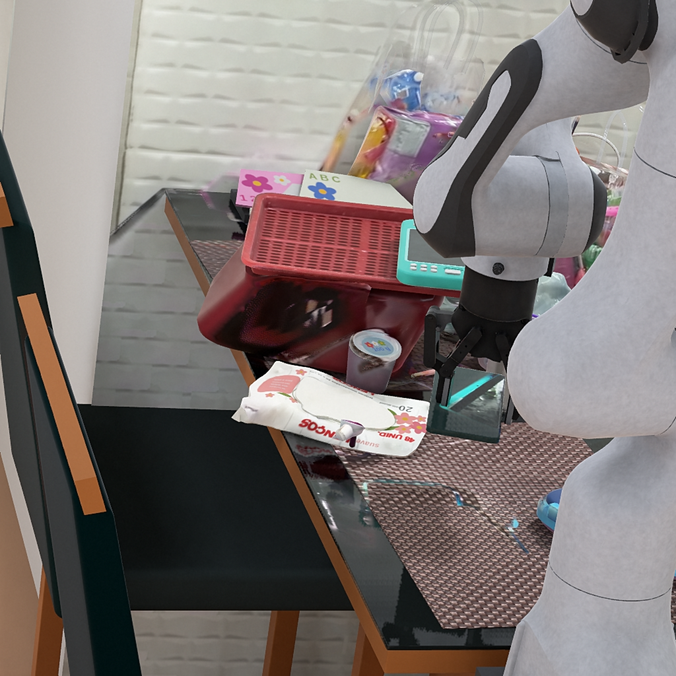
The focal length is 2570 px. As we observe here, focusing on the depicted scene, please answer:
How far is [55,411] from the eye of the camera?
7.978ft

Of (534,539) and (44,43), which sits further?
(44,43)

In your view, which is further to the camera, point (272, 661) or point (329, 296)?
point (272, 661)

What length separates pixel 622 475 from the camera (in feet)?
7.205

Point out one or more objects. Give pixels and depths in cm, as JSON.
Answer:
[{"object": "black phone", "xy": [476, 397], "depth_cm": 266.8}, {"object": "small tube", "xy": [344, 430], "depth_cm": 272.6}]

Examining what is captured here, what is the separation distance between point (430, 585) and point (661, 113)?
654mm

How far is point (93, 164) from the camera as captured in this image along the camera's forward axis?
3630 millimetres

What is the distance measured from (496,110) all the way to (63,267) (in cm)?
164.4

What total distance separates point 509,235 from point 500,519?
39.1 cm

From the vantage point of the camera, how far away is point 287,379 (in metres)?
2.866

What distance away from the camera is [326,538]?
2628 millimetres

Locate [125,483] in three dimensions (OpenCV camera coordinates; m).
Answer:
(-0.278, 0.191, 3.365)

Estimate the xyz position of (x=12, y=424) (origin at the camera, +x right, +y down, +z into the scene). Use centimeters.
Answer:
(-43.3, 11.5, 342.3)

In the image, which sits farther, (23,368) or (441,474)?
(23,368)

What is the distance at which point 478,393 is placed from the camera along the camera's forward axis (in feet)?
8.789

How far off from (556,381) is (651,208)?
0.525 ft

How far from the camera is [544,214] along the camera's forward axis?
7.899 feet

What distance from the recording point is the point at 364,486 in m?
2.705
